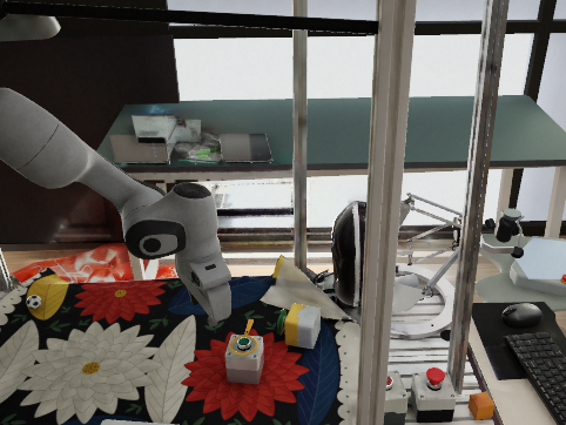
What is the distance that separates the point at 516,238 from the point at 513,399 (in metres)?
1.312

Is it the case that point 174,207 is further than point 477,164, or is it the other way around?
point 174,207

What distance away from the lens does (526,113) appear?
2.608 m

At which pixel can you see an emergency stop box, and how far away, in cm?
(428,398), 119.6 cm

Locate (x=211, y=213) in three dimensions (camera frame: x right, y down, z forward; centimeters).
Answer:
(-13.4, 0.1, 118.0)

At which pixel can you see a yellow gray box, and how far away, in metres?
(304, 319), 1.396 metres

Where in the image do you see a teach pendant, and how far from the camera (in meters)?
(563, 274), 2.168 meters

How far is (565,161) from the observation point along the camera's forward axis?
2.219m

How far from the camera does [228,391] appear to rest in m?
1.313

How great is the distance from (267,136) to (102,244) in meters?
1.208

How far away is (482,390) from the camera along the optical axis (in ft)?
4.346

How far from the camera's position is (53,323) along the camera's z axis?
1517 millimetres

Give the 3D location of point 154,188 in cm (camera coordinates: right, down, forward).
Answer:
(-25.8, -4.8, 125.5)

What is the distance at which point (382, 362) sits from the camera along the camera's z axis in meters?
0.748

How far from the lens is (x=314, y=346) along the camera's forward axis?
142.1 cm

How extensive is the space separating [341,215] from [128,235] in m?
0.520

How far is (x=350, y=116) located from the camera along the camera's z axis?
102.60 inches

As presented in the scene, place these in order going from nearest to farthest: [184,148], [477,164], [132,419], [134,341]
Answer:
[477,164] < [132,419] < [134,341] < [184,148]

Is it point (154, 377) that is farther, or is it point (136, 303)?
point (136, 303)

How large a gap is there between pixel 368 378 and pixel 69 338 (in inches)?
36.72
